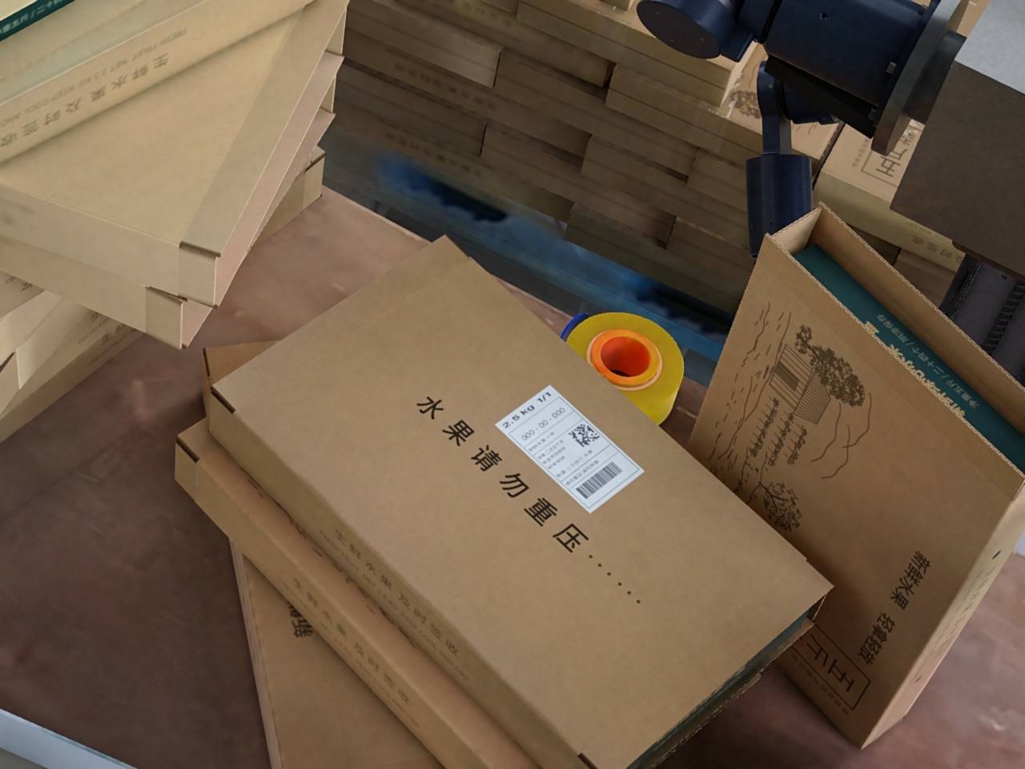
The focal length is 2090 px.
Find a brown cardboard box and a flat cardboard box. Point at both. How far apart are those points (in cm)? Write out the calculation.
Brown cardboard box: pixel (761, 425), depth ≈ 197.0 cm
Flat cardboard box: pixel (603, 524), depth ≈ 195.5 cm
Gap in the image plane ≈ 17.6 cm
Depth gap = 197.0 - 195.5 = 1.5 cm
Total distance = sqrt(gap in the image plane^2 + depth gap^2) = sqrt(17.6^2 + 1.5^2) = 17.7 cm
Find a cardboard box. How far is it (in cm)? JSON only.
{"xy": [340, 596], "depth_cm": 195.5}
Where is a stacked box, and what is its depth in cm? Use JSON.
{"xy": [223, 142], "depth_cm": 180.4}
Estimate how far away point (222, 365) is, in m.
2.183
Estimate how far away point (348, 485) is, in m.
1.940
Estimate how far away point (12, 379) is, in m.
2.018
